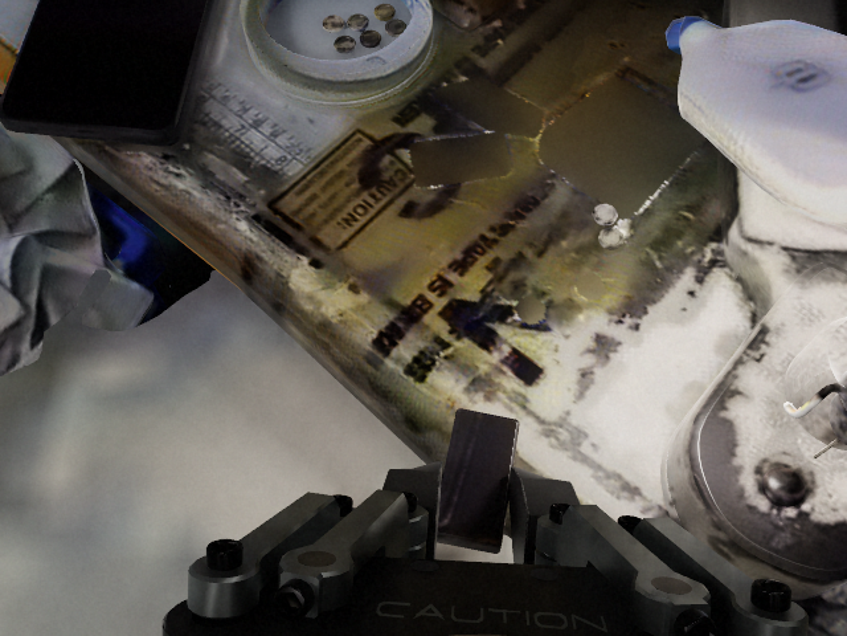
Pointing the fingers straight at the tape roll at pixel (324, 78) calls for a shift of six centimetres to the left and fourteen centimetres up.
